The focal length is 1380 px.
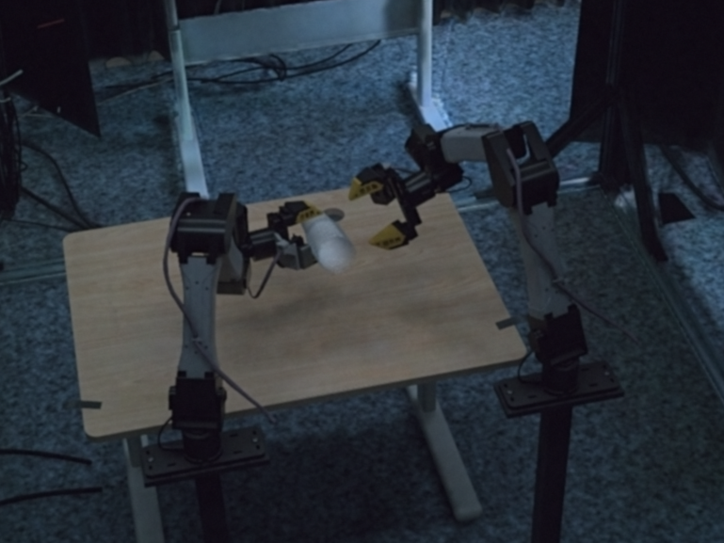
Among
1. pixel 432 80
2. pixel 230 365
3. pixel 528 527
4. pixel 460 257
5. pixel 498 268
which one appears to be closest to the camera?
pixel 230 365

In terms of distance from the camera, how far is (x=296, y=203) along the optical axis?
253.7cm

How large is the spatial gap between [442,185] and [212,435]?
633 mm

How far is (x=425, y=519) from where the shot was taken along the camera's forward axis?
2.97 m

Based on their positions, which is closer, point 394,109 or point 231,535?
point 231,535

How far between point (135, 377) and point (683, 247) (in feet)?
5.81

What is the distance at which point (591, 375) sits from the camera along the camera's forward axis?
7.896 feet

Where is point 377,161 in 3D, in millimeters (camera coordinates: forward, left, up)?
(4039, -44, 321)

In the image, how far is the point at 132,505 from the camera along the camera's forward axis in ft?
9.75

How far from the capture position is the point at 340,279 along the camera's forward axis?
2.66 meters

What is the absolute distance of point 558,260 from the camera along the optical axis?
7.517ft

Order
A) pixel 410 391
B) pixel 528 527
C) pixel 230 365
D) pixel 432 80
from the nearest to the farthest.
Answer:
pixel 230 365, pixel 528 527, pixel 410 391, pixel 432 80

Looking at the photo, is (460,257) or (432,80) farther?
(432,80)

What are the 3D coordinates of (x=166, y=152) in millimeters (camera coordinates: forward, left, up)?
(4107, 583, 353)

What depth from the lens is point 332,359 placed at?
248.5 cm

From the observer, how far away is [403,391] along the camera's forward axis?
10.767 feet

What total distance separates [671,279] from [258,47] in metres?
1.36

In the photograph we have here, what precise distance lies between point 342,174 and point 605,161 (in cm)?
74.5

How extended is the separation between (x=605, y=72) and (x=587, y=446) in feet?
4.13

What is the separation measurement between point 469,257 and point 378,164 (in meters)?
0.32

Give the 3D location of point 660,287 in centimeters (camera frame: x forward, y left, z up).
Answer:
(351.2, -75.2, -4.0)

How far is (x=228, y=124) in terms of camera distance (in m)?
4.22

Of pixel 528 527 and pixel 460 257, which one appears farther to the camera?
pixel 528 527
